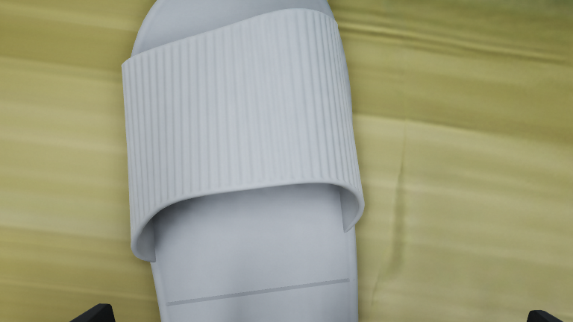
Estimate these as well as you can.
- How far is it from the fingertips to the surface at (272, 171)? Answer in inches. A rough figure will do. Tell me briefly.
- roughly 2 inches
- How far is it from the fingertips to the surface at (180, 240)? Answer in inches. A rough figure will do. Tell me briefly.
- roughly 4 inches
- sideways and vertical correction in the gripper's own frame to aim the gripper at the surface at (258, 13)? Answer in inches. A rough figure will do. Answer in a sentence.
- It's 1 inch left and 2 inches up in the gripper's frame.
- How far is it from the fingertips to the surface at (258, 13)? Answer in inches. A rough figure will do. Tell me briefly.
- roughly 6 inches
